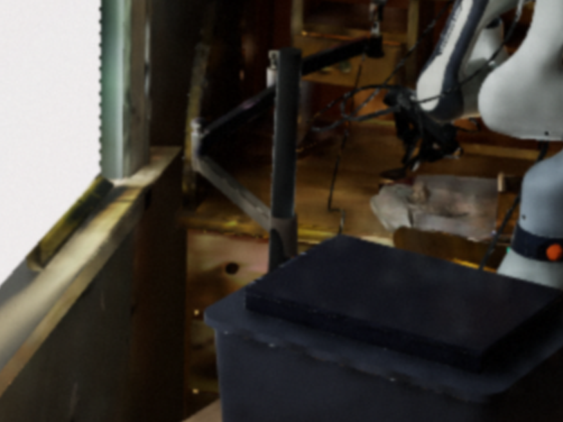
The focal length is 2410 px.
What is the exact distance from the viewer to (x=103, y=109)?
13.433ft

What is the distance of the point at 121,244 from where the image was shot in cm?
417.7

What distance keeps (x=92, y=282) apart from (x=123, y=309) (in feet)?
0.735

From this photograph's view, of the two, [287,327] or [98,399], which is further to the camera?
[98,399]

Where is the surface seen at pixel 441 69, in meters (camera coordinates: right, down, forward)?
(0.257, -0.228, 3.901)

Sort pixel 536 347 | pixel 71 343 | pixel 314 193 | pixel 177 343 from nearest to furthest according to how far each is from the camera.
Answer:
1. pixel 536 347
2. pixel 71 343
3. pixel 314 193
4. pixel 177 343

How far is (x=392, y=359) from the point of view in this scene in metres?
3.140

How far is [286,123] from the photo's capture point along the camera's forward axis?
3504mm

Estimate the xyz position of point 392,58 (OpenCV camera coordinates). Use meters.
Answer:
(0.200, -0.275, 4.366)

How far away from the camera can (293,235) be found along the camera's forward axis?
3.572 m

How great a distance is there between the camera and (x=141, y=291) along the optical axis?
4.347m

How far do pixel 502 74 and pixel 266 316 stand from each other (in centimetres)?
59.6

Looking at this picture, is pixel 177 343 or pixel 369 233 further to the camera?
pixel 177 343

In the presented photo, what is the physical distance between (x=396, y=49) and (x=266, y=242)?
1.456 feet

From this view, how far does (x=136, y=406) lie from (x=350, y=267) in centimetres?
115.2

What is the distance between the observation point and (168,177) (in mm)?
4449

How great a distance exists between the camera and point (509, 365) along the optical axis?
3139 mm
